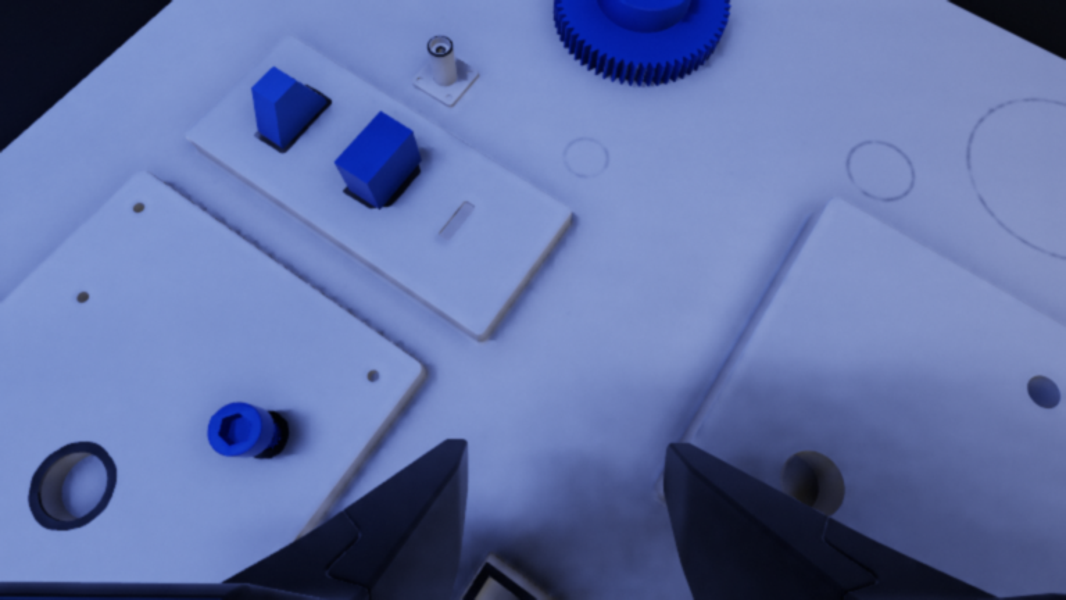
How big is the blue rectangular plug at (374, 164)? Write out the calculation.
True size ≈ 2.6 cm
Opposite edges: (351, 191), (406, 127)
Size in pixels = √((406 - 351)² + (191 - 127)²) = 84 px
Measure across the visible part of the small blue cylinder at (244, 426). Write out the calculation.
True size ≈ 1.3 cm
Opposite edges: (244, 402), (244, 457)
Size in pixels = 457 - 402 = 55 px
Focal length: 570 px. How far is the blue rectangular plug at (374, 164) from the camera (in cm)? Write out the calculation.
Depth = focal length × true size / size in pixels = 570 × 2.6 / 84 = 17.6 cm
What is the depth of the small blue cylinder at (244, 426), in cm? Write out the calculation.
Depth = focal length × true size / size in pixels = 570 × 1.3 / 55 = 13.5 cm
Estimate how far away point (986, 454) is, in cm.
15.4
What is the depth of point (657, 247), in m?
0.18
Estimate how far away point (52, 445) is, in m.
0.15
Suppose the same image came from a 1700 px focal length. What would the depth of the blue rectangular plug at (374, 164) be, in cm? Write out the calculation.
Depth = focal length × true size / size in pixels = 1700 × 2.6 / 84 = 52.6 cm
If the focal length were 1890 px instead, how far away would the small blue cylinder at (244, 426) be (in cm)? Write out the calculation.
Depth = focal length × true size / size in pixels = 1890 × 1.3 / 55 = 44.7 cm
